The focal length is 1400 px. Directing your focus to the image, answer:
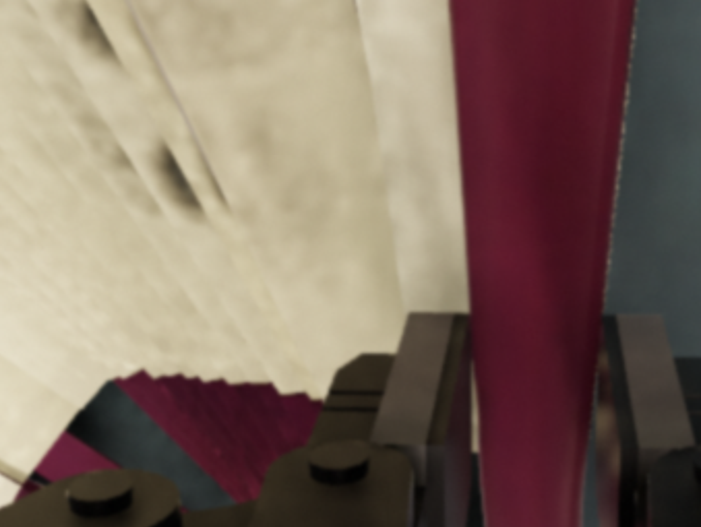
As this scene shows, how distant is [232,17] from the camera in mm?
144

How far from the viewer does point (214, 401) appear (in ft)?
0.669

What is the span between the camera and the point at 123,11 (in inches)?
5.97

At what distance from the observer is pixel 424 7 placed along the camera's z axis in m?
0.142

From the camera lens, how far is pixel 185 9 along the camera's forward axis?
0.142 m

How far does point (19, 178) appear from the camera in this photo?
0.187m

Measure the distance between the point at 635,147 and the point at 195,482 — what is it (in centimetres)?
10.1

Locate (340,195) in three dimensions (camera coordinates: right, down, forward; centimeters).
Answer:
(-0.1, -0.8, 15.7)

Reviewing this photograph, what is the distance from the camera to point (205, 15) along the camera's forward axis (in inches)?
5.63

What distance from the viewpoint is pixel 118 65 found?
0.522ft

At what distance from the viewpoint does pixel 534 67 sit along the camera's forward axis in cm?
13.5

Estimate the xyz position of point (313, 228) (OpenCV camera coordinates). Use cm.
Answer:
(-0.4, -0.4, 15.9)

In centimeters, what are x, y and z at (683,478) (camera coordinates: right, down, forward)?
(2.7, 1.7, 11.1)
